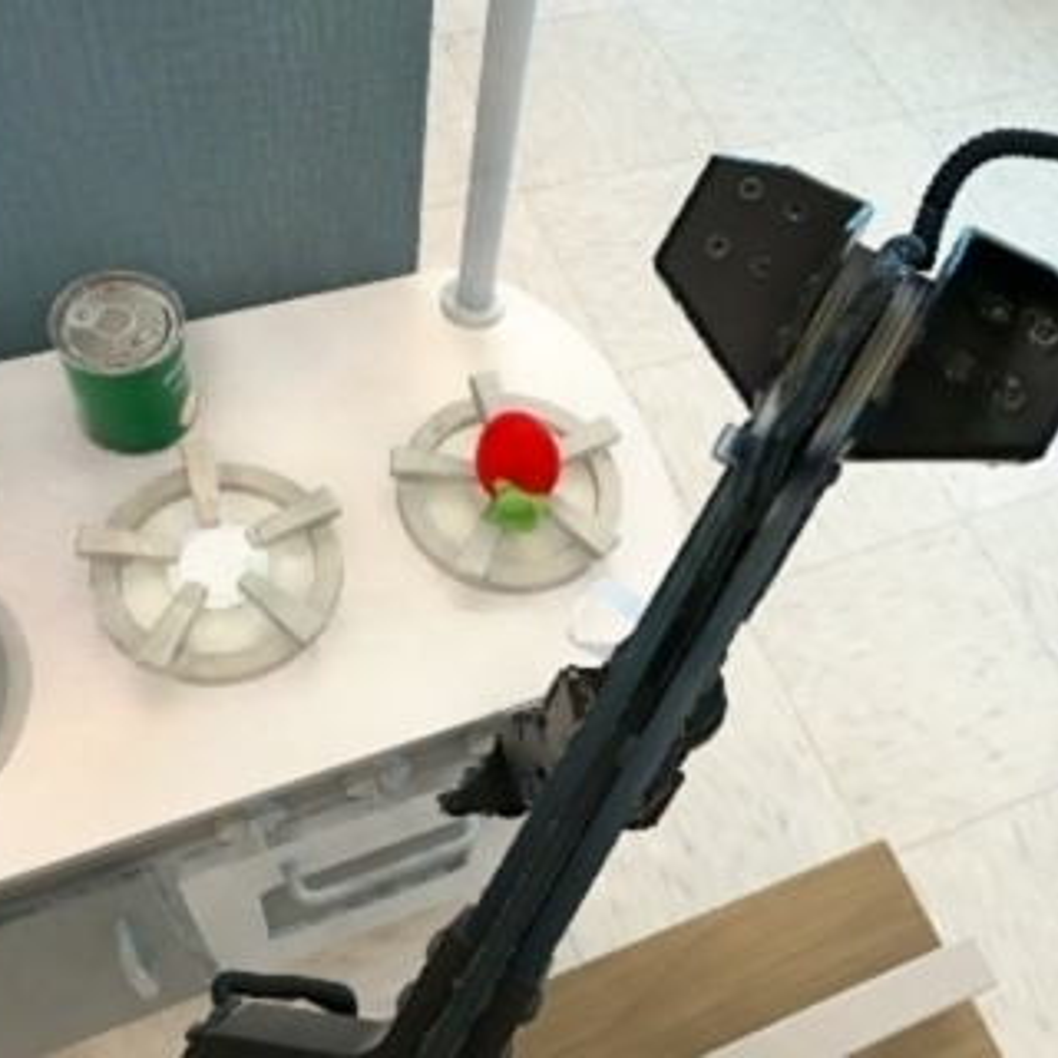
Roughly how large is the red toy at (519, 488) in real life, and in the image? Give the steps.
Real size ≈ 6.7 cm
Opposite edges: (519, 409), (519, 532)
Apparent size = 532 - 409 = 123 px
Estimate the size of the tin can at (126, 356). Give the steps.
Real size ≈ 10.1 cm
Opposite edges: (99, 274), (158, 452)
Apparent size = √((158 - 99)² + (452 - 274)²) = 188 px
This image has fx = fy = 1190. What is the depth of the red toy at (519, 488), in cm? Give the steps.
Distance = focal length × real size / apparent size = 1190 × 6.7 / 123 = 64.8 cm
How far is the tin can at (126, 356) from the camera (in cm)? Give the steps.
Distance = focal length × real size / apparent size = 1190 × 10.1 / 188 = 63.9 cm
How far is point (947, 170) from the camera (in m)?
0.281
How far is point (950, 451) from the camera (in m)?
0.276
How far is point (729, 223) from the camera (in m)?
0.288
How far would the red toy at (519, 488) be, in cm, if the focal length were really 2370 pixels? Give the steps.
Distance = focal length × real size / apparent size = 2370 × 6.7 / 123 = 129.1 cm
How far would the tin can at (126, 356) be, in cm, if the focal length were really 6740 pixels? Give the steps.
Distance = focal length × real size / apparent size = 6740 × 10.1 / 188 = 362.1 cm
